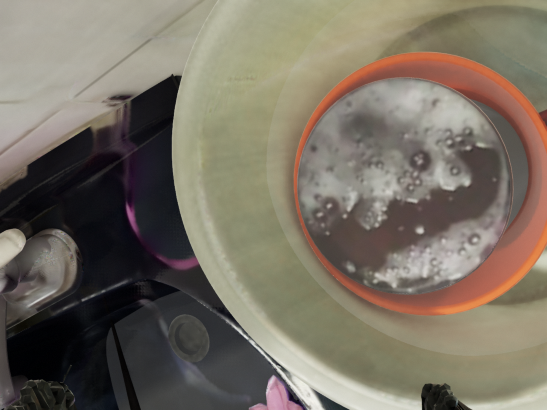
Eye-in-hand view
please estimate depth for pixel (259,232)
=> 13.9 inches
Along the viewing direction, how far away is pixel (172,97)?
=> 15.7 inches
Between pixel (500,387) and pixel (47,372), what's the distance?
=> 19.4 inches
Under 10 inches from the camera, pixel (47,372)?
=> no
Compared with pixel (22,219), is pixel (500,387) closer to the camera?
=> yes
